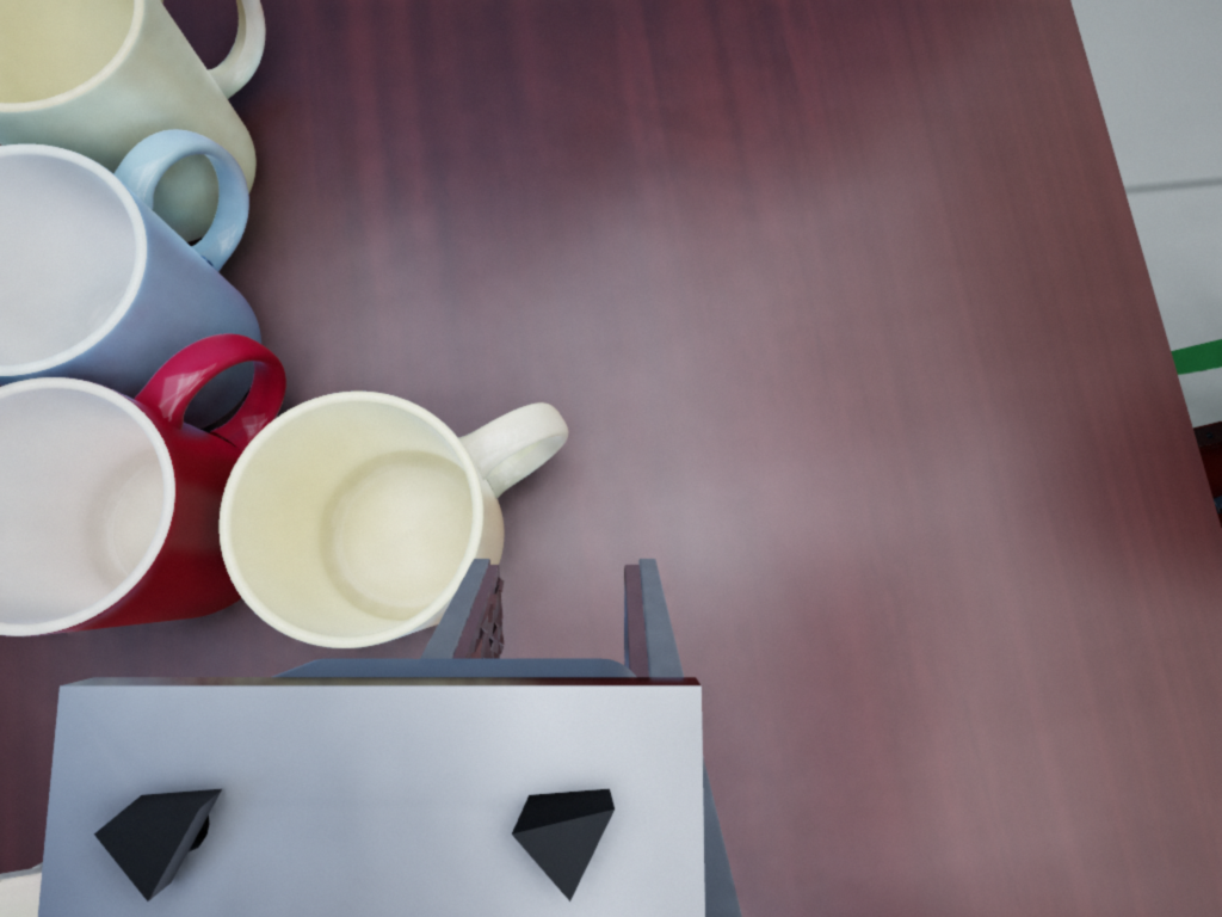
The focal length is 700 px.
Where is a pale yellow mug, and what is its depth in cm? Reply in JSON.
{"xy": [356, 547], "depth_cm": 30.5}
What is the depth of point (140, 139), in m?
0.27
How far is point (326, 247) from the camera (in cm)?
33.6
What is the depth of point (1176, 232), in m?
1.23
